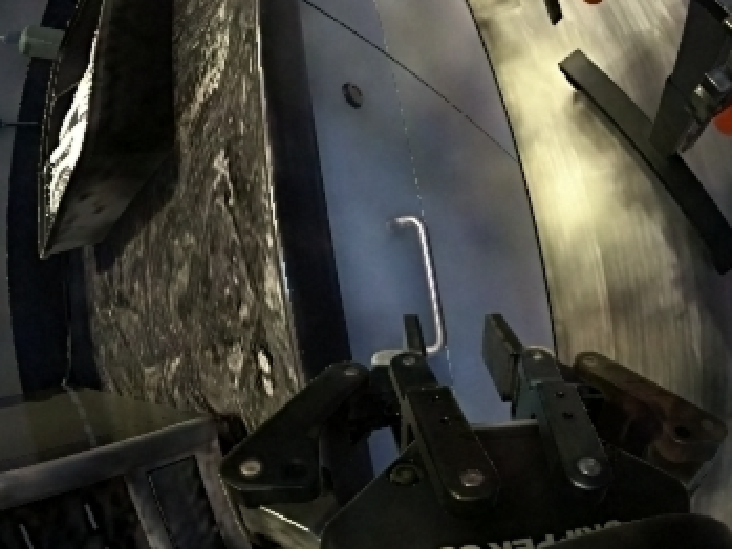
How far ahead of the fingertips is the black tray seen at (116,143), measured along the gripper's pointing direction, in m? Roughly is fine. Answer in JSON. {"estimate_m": 0.08}
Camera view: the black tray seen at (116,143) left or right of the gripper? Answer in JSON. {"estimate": "left"}
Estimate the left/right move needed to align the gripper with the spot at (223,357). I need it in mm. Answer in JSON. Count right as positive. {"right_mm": -129}
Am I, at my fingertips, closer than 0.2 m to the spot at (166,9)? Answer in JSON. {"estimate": false}
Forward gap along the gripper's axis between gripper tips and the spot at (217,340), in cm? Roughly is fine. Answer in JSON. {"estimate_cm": 5}
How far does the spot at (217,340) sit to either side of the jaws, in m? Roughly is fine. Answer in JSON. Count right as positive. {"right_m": -0.13}
